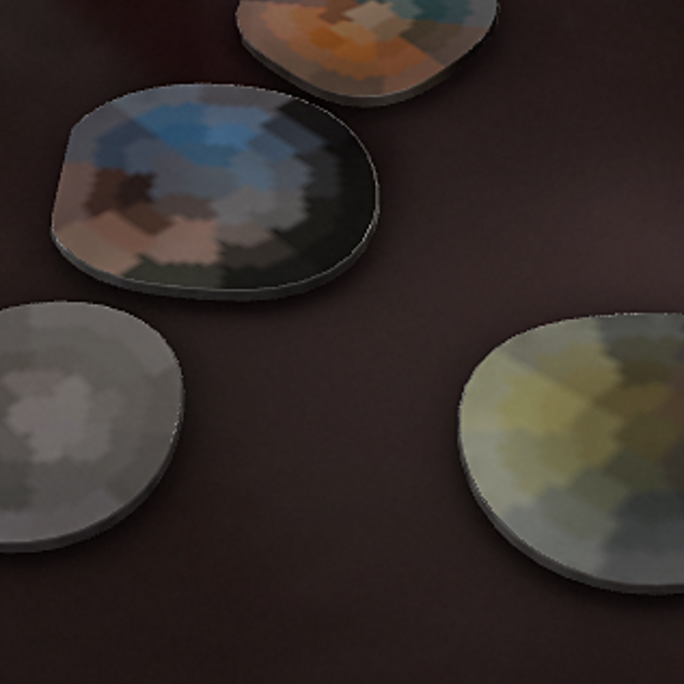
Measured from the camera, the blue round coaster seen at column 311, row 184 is forty-two centimetres away.
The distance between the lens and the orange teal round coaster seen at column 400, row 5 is forty-seven centimetres.
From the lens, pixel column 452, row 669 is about thirty-four centimetres away.
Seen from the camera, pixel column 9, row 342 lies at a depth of thirty-nine centimetres.
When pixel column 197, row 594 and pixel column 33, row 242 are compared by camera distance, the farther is pixel column 33, row 242.
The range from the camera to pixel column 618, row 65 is forty-six centimetres.
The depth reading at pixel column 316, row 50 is forty-six centimetres.
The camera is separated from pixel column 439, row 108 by forty-five centimetres.
